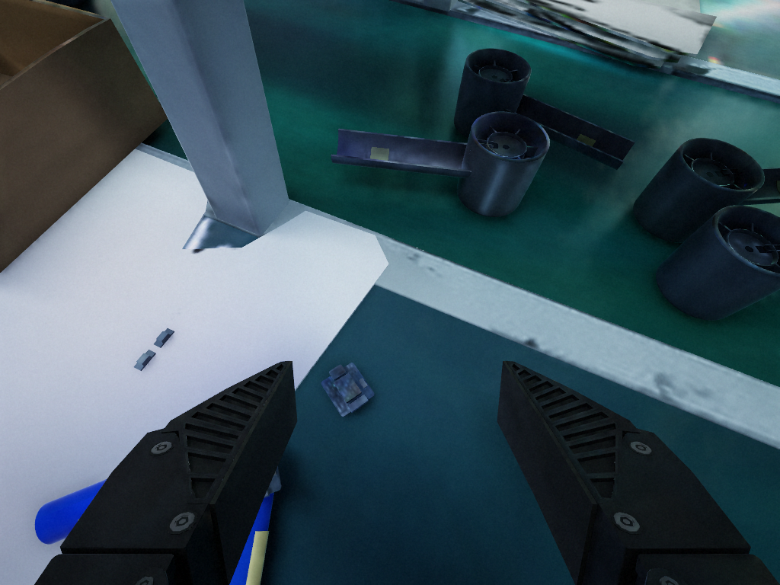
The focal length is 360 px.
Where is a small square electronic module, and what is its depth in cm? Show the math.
Location: (343, 380)
Edge pixels: (333, 368), (359, 407)
Apparent span = sqrt((359 - 333)^2 + (407 - 368)^2) = 47 px
Physical span ≈ 2.9 cm
Distance = focal length * physical span / apparent span = 360 * 2.9 / 47 = 22.2 cm
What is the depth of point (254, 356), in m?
0.234
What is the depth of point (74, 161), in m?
0.283
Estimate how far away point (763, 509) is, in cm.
20.6
